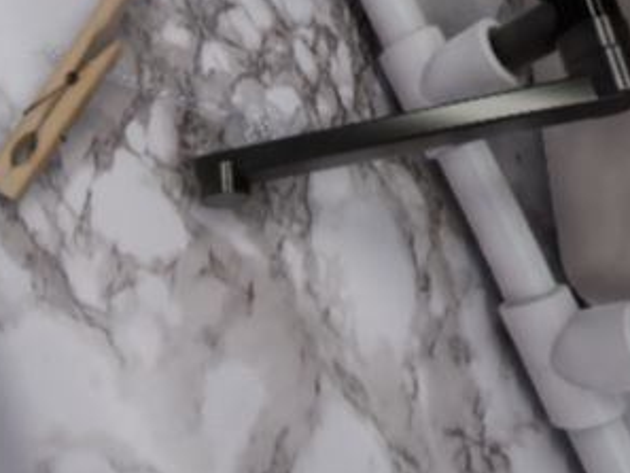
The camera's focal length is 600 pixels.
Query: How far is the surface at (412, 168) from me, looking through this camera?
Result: Approx. 34.4 cm
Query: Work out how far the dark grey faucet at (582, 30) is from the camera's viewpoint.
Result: Approx. 27.0 cm
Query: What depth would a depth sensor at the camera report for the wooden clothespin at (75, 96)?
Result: Approx. 26.3 cm
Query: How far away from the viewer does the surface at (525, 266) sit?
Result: Approx. 32.1 cm
